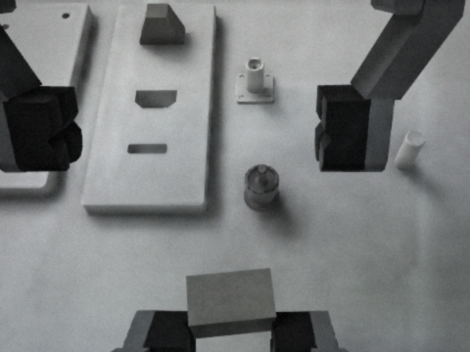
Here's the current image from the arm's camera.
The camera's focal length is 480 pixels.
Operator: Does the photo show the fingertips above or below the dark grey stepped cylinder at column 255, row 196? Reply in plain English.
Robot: The fingertips appear below the dark grey stepped cylinder at column 255, row 196 in the photo.
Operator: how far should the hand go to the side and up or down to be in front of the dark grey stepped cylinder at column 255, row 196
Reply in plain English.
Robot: You point straight at the dark grey stepped cylinder at column 255, row 196 after moving 0.007 m to the right and 0.014 m up.
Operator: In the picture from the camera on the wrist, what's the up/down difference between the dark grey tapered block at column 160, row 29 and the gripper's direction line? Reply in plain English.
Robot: From the hand camera's perspective, the dark grey tapered block at column 160, row 29 is offset from the gripper centerline by 0.074 m up.
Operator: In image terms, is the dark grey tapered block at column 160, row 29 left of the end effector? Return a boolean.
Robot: True
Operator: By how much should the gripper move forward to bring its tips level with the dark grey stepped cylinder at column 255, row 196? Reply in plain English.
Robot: Only counting the approach direction, the dark grey stepped cylinder at column 255, row 196 is forward of the fingertip plane by 0.066 m.
